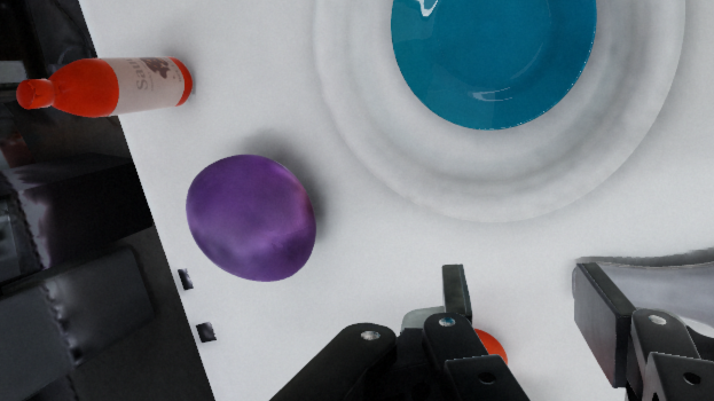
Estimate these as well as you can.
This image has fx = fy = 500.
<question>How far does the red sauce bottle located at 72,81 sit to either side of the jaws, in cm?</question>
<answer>left by 21.4 centimeters</answer>
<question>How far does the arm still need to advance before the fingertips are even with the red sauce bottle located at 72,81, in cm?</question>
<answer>9.5 centimeters</answer>
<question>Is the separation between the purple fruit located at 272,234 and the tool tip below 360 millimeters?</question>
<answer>yes</answer>
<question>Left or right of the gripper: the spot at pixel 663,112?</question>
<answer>right</answer>
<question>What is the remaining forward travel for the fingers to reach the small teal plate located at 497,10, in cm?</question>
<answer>9.3 centimeters</answer>
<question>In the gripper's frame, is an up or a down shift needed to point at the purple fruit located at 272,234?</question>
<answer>down</answer>
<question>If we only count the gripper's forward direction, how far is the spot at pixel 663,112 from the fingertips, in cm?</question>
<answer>7.1 centimeters</answer>
